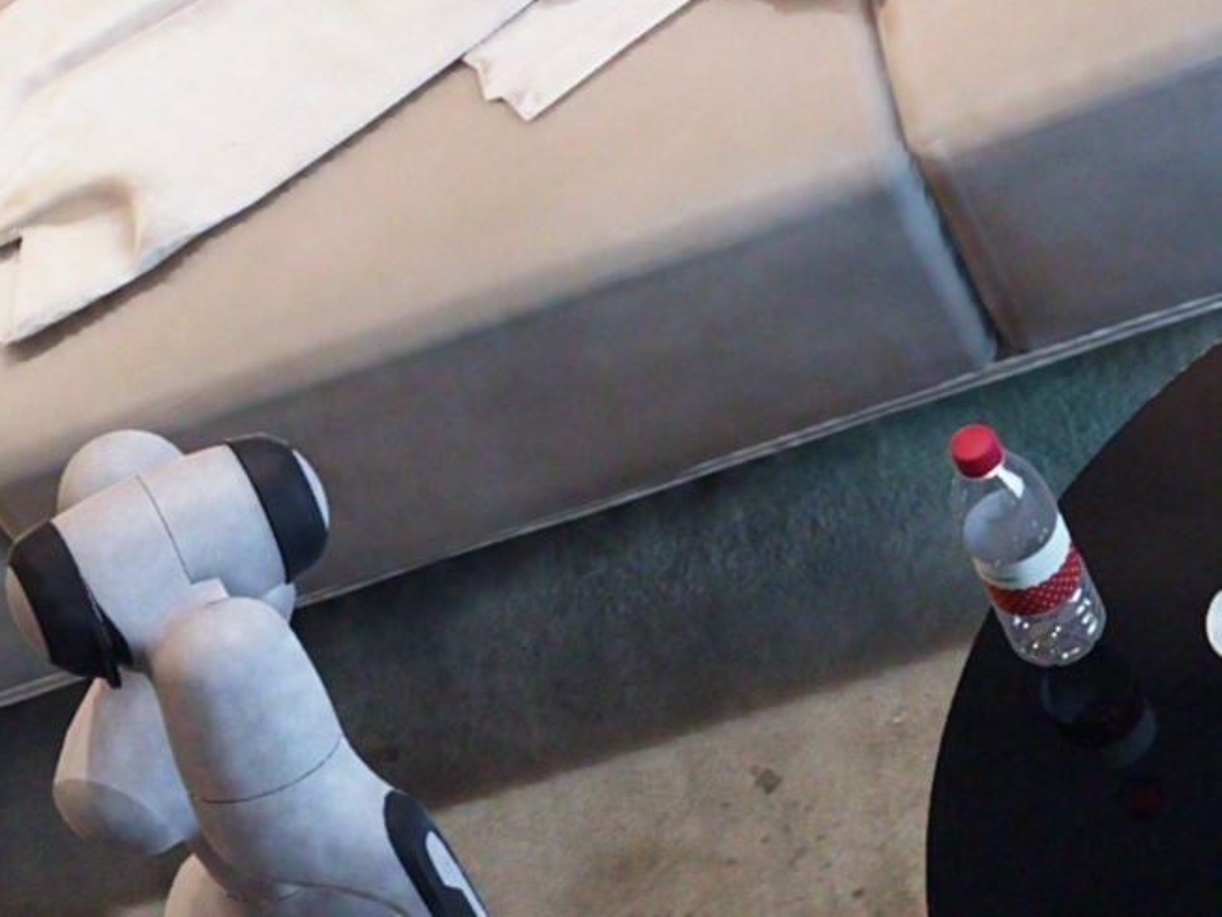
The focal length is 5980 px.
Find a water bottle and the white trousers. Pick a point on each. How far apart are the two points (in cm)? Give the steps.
Water bottle: at (994, 518), depth ≈ 378.9 cm
White trousers: at (195, 75), depth ≈ 452.3 cm
Gap in the image plane ≈ 60.4 cm
Depth gap = 452.3 - 378.9 = 73.4 cm
Total distance = √(gap in the image plane² + depth gap²) = √(60.4² + 73.4²) = 95.1 cm
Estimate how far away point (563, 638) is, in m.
4.633
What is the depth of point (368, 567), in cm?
453.3
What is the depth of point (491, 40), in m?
4.441
